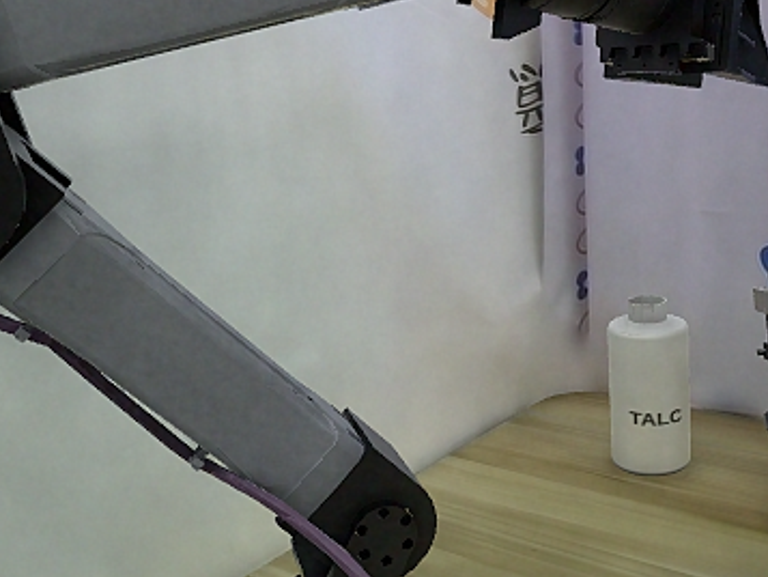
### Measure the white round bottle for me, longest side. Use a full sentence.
Tip to tip, the white round bottle measures about 6.1 in.

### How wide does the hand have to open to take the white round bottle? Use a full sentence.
The true width of the white round bottle is 2.6 in.

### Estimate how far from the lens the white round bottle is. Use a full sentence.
Seen from the camera, the white round bottle lies at a depth of 30.9 in.

